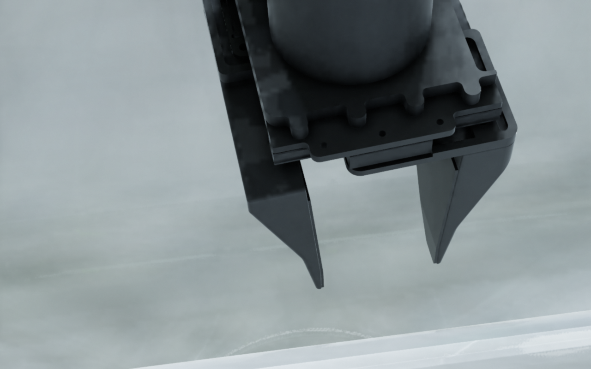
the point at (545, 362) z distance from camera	21.3 cm
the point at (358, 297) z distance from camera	58.1 cm
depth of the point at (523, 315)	55.9 cm
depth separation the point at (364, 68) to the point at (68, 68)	22.4 cm
